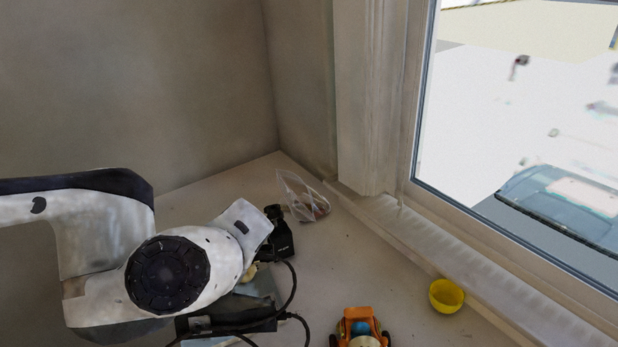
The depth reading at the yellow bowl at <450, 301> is 63.4 centimeters.
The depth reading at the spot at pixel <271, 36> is 94.0 centimeters.
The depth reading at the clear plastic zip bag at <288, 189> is 79.0 centimeters.
